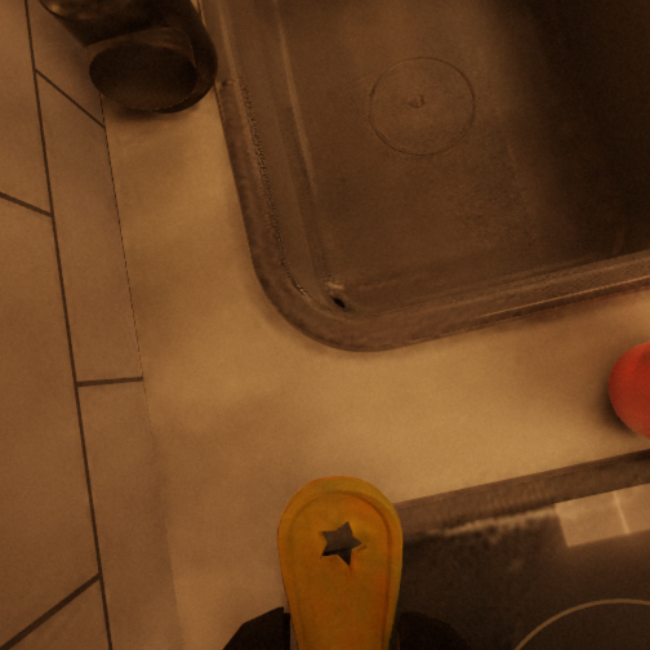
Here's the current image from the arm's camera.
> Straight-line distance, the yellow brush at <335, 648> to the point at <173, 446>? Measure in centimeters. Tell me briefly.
I get 8.4 cm.
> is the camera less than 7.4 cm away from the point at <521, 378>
no
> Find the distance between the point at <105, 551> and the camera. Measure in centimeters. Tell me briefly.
It's about 12.9 cm away.
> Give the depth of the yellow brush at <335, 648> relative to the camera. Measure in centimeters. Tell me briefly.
Depth: 10.6 cm.
